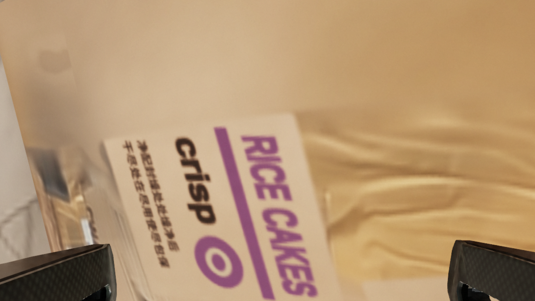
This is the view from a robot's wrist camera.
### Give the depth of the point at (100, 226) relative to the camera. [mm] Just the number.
404

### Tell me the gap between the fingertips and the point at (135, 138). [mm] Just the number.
246

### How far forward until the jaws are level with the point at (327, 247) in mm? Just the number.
128

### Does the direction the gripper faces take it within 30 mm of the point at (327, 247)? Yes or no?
no

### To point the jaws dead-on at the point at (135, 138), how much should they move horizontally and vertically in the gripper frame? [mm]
left by 94 and down by 28

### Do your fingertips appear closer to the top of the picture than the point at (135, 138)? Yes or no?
no

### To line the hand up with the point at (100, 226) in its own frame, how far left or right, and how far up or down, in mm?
left by 135 and down by 107

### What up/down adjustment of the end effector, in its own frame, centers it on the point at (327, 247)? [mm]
down by 59

